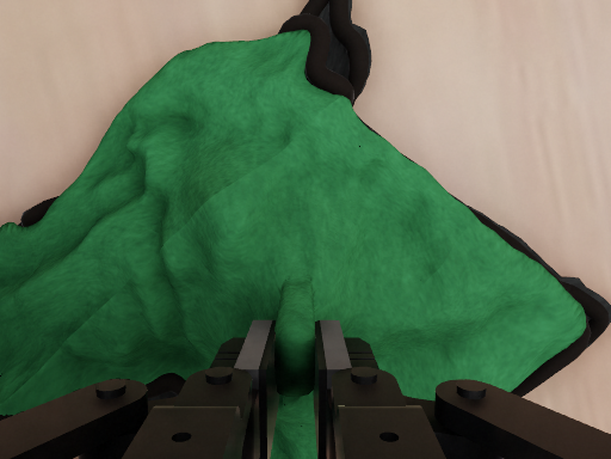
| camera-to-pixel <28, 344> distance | 178 mm |
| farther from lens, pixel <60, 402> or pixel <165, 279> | pixel <165, 279> |
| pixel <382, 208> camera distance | 175 mm |
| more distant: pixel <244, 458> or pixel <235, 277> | pixel <235, 277> |
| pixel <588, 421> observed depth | 220 mm |
